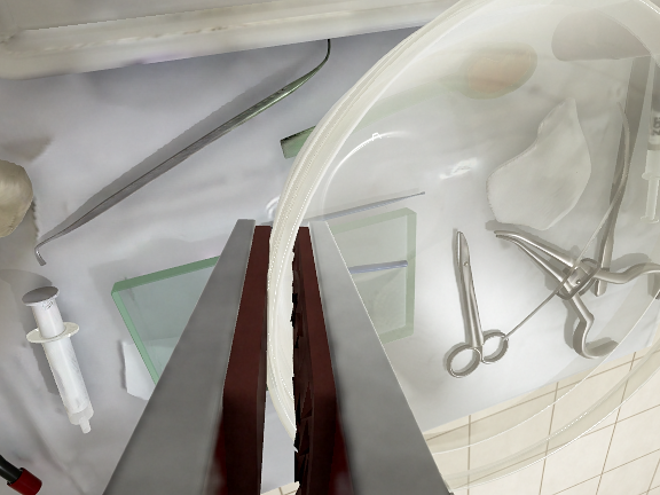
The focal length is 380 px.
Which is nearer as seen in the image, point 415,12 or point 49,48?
point 49,48

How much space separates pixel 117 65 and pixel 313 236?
116mm

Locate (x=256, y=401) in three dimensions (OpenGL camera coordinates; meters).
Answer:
(-0.007, -0.014, -0.033)

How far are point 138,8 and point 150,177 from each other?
62mm

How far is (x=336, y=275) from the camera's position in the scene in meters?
0.052

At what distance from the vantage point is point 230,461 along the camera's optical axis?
35mm

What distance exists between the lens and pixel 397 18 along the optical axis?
0.156 metres

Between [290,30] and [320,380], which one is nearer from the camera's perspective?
[320,380]

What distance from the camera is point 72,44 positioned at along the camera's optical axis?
4.85 inches

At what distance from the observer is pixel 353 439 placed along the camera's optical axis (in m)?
0.029

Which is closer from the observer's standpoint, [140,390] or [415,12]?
[415,12]

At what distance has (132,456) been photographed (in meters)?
0.025

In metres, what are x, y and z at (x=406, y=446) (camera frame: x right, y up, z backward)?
(0.005, -0.015, -0.029)

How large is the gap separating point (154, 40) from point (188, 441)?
0.145 metres

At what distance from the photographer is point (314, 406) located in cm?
3.3

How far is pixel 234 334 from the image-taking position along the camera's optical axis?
40mm

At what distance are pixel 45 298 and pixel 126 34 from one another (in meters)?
0.114
